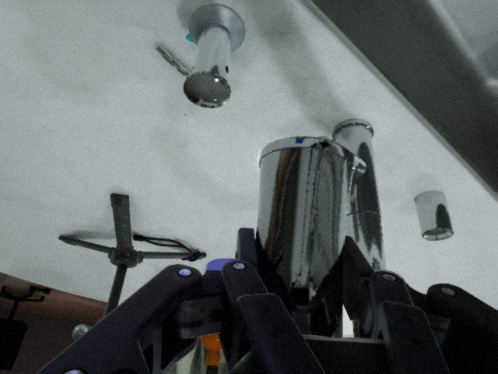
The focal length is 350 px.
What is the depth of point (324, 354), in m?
0.088
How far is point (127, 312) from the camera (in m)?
0.093
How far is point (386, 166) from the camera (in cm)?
48.3
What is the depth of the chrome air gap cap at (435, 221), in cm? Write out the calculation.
Physical size ≈ 7.4 cm
Endpoints: (429, 190), (439, 240)
Size in the image = sqrt((439 - 429)^2 + (240 - 190)^2) = 51 px
Distance from the camera = focal length * physical size / size in the image = 350 * 7.4 / 51 = 50.8 cm
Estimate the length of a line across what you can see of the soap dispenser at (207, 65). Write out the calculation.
Physical size ≈ 7.0 cm
Endpoints: (206, 108), (208, 27)
Size in the image = sqrt((208 - 206)^2 + (108 - 27)^2) = 81 px
